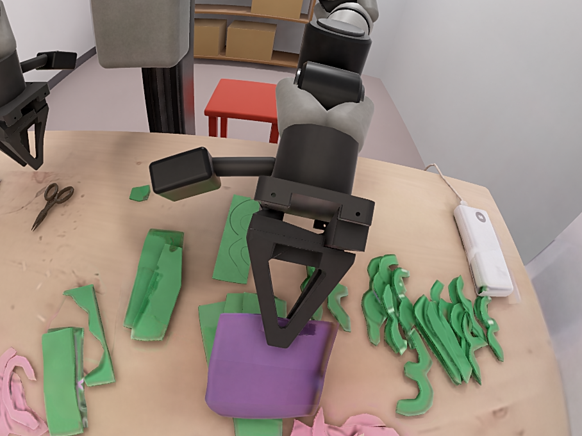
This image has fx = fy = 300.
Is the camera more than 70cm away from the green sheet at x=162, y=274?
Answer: no
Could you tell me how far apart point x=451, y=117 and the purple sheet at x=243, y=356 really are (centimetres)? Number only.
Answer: 183.2
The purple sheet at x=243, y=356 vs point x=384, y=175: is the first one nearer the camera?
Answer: yes
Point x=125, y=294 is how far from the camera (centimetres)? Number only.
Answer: 26.4
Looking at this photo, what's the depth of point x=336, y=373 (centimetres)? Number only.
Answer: 25.2
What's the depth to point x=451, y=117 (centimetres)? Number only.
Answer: 154.6
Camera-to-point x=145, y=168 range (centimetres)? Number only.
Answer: 38.0
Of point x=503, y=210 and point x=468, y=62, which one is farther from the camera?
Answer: point x=468, y=62
